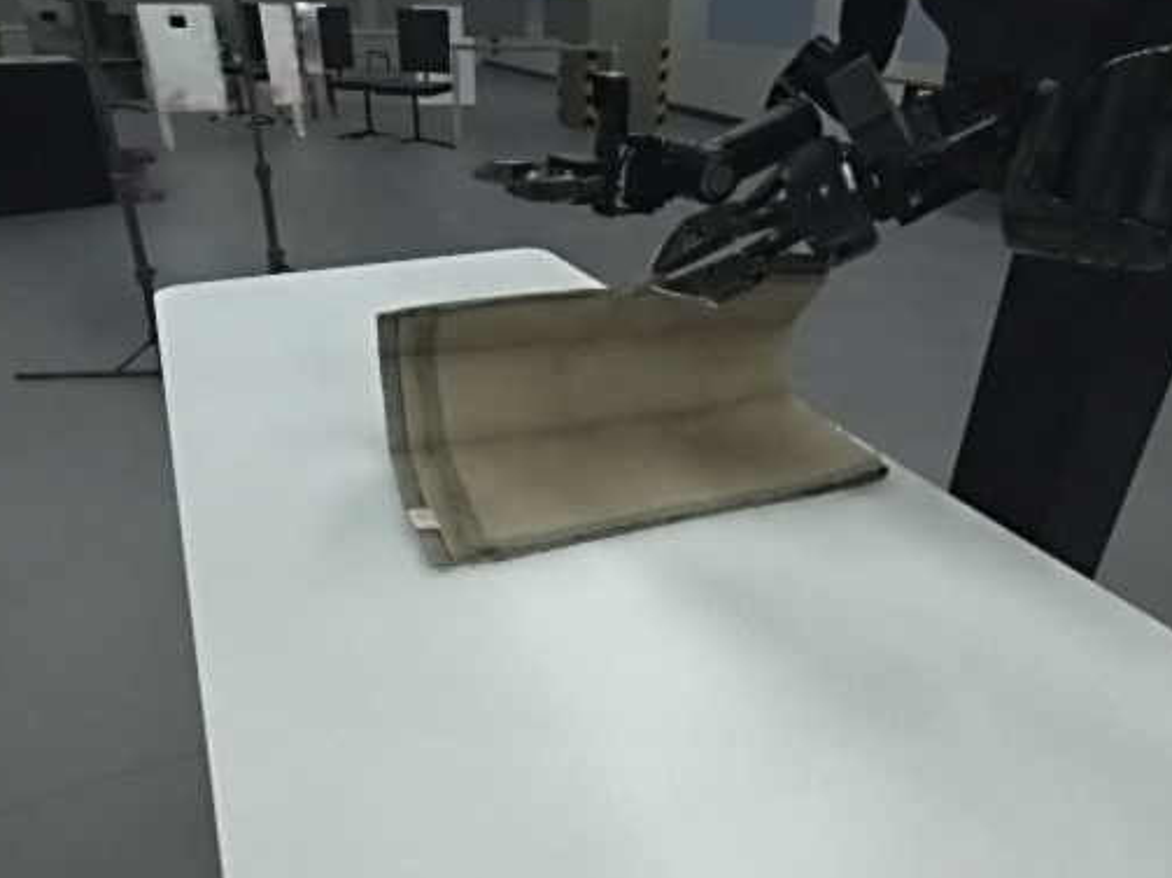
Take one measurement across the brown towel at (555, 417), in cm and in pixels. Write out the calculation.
Actual size ≈ 40.3 cm
Opposite edges: (389, 445), (789, 378)
Size in pixels = √((789 − 389)² + (445 − 378)²) = 406 px
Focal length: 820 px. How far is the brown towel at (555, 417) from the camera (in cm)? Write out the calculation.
Depth = focal length × actual size ÷ size in pixels = 820 × 40.3 ÷ 406 = 81.4 cm
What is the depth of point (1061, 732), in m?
0.476
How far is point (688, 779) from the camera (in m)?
0.441
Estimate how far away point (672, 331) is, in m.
0.789
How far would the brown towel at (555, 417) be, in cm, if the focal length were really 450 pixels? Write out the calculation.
Depth = focal length × actual size ÷ size in pixels = 450 × 40.3 ÷ 406 = 44.7 cm
